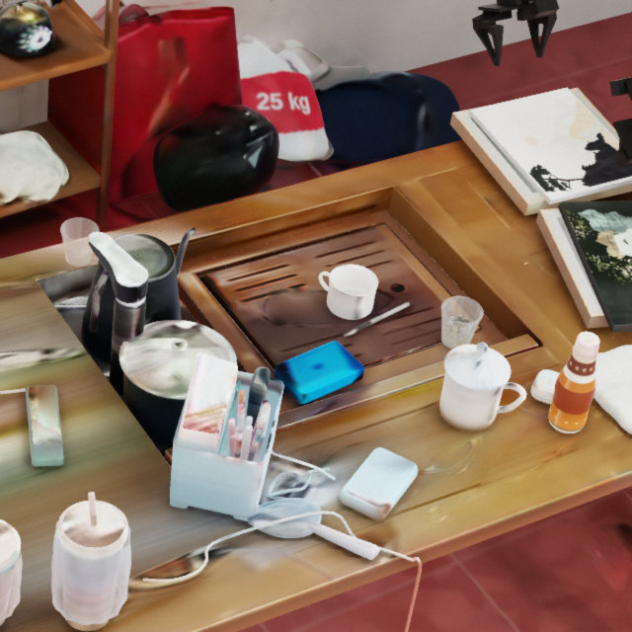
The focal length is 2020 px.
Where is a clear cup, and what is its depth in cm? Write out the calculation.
Location: (74, 230)
Edge pixels: (70, 264), (82, 217)
Span in pixels = √((82 − 70)² + (264 − 217)²) = 49 px
True span ≈ 7.5 cm
Distance = focal length × true span ÷ span in pixels = 2020 × 7.5 ÷ 49 = 309.2 cm
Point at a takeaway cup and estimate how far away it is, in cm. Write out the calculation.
Location: (95, 560)
Edge pixels: (51, 561), (131, 561)
Span in pixels = 131 − 51 = 80 px
True span ≈ 9.9 cm
Distance = focal length × true span ÷ span in pixels = 2020 × 9.9 ÷ 80 = 250.0 cm
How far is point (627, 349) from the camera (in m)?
3.064
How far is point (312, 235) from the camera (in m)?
3.306
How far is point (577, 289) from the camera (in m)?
3.155
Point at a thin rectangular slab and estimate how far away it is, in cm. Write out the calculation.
Location: (42, 433)
Edge pixels: (28, 427), (60, 424)
Span in pixels = √((60 − 28)² + (427 − 424)²) = 32 px
True span ≈ 4.3 cm
Distance = focal length × true span ÷ span in pixels = 2020 × 4.3 ÷ 32 = 271.4 cm
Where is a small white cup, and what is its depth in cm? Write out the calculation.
Location: (356, 289)
Edge pixels: (343, 264), (361, 318)
Span in pixels = √((361 − 343)² + (318 − 264)²) = 57 px
True span ≈ 9.1 cm
Distance = focal length × true span ÷ span in pixels = 2020 × 9.1 ÷ 57 = 322.5 cm
